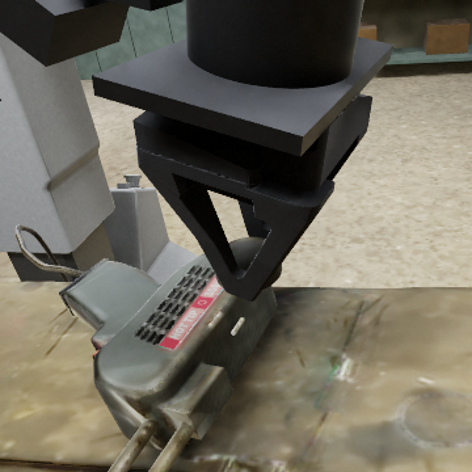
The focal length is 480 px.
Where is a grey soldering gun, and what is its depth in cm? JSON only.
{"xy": [202, 327], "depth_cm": 24.9}
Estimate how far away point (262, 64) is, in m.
0.14
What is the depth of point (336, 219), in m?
2.17
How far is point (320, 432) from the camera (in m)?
0.25
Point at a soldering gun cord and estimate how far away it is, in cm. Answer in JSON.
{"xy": [64, 272], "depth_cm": 36.9}
